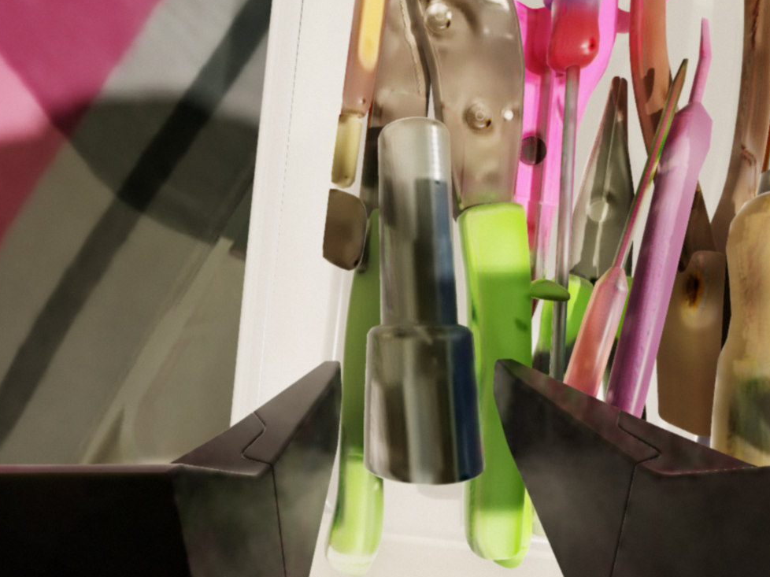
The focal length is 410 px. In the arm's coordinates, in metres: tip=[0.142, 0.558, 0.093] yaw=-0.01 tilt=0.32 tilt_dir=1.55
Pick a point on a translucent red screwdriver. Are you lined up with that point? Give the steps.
Translucent red screwdriver: pixel (598, 314)
Spot straight below the gripper: (410, 364)
Offset right in the image ~ 0.055 m
Offset up in the image ~ 0.016 m
Image right, in the arm's axes = (cos(yaw), sin(yaw)) = (cos(-0.01), sin(-0.01)) = (1.000, -0.010)
Image up, in the arm's axes = (-sin(yaw), cos(yaw)) = (0.010, 1.000)
Move = offset right * image right + offset up * image up = 0.055 * (1.000, -0.010) + 0.016 * (0.010, 1.000) = (0.055, 0.015) m
Target = tip + move = (0.142, 0.558) + (0.055, 0.015) = (0.197, 0.573) m
Length of the move = sqrt(0.055**2 + 0.015**2) = 0.057 m
Lined up (within 0.02 m)? 0.057 >= 0.02, so no
